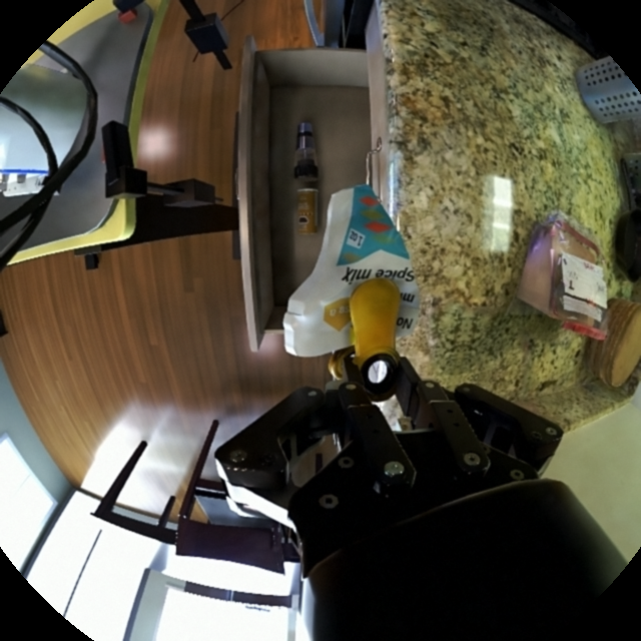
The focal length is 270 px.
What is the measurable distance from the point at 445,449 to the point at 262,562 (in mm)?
1084

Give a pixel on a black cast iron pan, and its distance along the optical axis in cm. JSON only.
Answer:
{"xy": [622, 268], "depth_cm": 28.1}

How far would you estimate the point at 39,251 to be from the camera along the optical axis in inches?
9.01

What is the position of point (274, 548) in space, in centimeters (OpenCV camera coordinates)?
(-17.4, 87.0, 76.5)

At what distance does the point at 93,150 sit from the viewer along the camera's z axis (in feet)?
0.61

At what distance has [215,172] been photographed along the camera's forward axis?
3.369ft

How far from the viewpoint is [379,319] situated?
0.495 ft

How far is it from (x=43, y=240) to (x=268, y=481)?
0.41 meters

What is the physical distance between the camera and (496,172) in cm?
25.9

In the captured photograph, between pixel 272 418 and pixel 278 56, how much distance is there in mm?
680

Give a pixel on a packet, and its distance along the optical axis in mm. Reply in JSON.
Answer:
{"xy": [336, 297], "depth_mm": 140}

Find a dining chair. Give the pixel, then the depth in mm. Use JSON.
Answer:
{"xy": [255, 547], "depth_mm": 759}

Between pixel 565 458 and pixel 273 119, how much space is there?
94.5 centimetres

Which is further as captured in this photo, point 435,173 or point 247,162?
point 247,162

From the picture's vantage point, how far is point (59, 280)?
3.735 ft

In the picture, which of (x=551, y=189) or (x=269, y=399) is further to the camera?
(x=269, y=399)

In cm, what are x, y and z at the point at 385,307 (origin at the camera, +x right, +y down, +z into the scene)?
(3.7, -0.7, 15.0)

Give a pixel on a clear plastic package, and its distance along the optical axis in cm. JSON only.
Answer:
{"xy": [554, 254], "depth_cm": 23.2}

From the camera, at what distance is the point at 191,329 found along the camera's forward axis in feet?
4.20

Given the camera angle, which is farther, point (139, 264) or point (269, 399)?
point (269, 399)

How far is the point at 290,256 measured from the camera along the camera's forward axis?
69.6 cm
